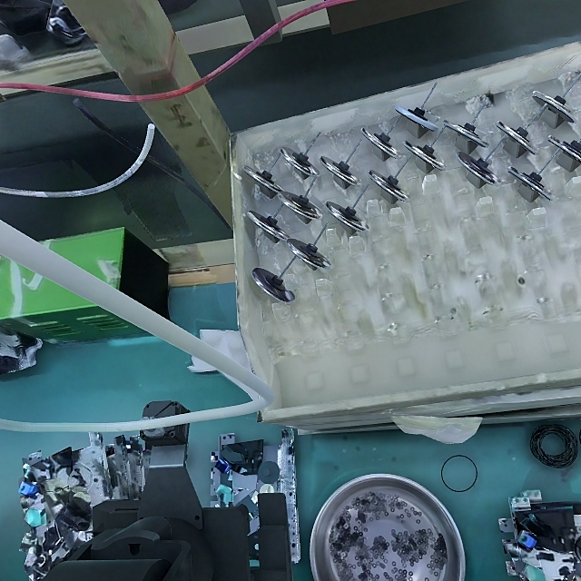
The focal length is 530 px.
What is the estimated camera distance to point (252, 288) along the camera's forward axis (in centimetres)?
40.2

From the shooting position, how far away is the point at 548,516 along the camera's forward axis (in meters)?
0.434

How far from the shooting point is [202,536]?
1.145 ft

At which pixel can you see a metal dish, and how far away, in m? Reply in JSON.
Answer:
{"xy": [457, 564], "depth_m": 0.446}

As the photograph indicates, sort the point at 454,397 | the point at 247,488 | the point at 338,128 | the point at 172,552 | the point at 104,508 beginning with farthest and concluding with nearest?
the point at 247,488 > the point at 338,128 > the point at 104,508 > the point at 454,397 > the point at 172,552

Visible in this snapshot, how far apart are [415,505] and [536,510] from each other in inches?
4.00

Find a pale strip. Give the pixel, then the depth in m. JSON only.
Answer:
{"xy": [21, 252], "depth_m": 0.102}

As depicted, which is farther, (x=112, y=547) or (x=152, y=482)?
(x=152, y=482)

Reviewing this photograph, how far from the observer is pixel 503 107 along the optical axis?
1.377ft

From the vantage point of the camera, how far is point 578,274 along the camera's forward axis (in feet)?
1.175

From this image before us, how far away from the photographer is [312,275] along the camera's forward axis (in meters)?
0.409

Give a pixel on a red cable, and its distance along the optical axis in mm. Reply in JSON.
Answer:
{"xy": [134, 97], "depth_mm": 367}

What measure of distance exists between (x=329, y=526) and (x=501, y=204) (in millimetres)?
323

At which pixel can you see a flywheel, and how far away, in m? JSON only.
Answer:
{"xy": [485, 172], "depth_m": 0.381}

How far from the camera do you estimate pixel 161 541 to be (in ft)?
1.013

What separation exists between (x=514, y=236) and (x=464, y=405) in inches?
5.16

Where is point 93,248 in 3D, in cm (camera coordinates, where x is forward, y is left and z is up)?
(55.2, 20.6, 4.4)

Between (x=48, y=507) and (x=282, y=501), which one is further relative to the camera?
(x=48, y=507)

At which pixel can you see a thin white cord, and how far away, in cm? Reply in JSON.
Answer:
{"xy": [133, 169], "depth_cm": 36.7}

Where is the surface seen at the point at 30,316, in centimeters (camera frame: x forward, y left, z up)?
(54.6, 27.0, -2.7)

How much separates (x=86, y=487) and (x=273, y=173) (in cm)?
31.9

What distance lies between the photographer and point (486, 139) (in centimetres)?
41.1
